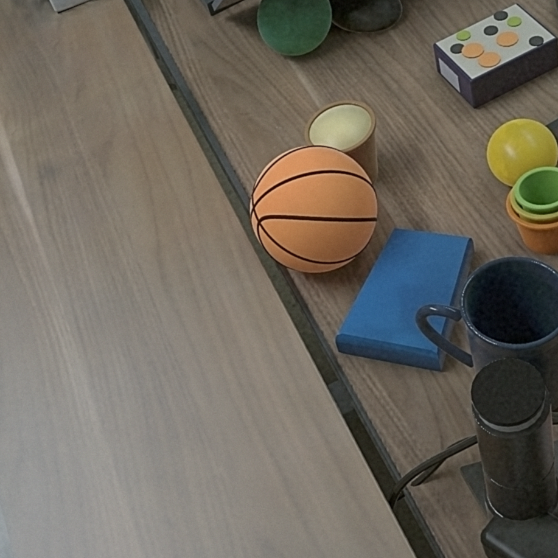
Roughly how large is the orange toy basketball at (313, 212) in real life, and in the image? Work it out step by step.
Actual size ≈ 10.8 cm
Edge pixels: (313, 145), (313, 272)
Apparent size = 272 − 145 = 127 px
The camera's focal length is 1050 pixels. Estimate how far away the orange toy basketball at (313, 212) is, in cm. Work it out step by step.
Depth = focal length × actual size / apparent size = 1050 × 10.8 / 127 = 89.3 cm
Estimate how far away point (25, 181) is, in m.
1.017
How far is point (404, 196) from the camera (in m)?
0.986
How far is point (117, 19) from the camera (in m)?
1.161
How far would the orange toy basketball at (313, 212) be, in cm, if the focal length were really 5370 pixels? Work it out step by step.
Depth = focal length × actual size / apparent size = 5370 × 10.8 / 127 = 456.7 cm
